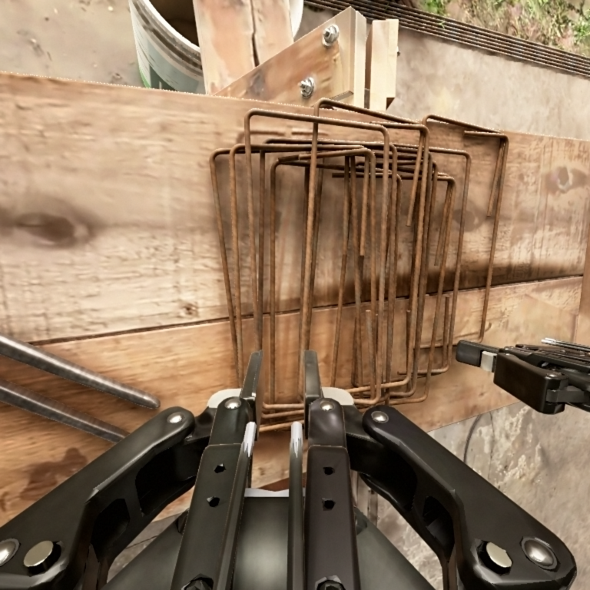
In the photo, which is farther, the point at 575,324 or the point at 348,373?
the point at 575,324

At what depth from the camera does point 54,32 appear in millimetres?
762

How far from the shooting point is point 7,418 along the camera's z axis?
0.203 m

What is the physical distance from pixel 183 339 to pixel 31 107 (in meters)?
0.166

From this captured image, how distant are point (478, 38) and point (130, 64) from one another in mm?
1291

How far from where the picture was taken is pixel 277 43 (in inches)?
21.89

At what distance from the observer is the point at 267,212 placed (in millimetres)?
244

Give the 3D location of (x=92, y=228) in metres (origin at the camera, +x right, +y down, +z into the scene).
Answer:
(-0.129, -0.042, 0.205)

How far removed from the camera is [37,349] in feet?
0.642

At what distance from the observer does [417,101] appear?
1.187m

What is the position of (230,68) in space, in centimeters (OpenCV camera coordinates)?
(-10.8, -37.6, 53.4)

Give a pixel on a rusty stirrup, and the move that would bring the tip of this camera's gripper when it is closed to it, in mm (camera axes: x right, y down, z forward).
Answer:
[255, 111], offset (-20, -156, 49)

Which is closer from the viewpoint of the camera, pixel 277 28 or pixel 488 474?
pixel 277 28

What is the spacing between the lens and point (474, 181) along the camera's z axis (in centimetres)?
31.5

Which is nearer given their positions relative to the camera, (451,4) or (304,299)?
(304,299)

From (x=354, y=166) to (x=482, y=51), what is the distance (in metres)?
1.526

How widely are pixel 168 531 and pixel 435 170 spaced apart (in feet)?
0.963

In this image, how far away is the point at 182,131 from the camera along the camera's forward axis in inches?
8.46
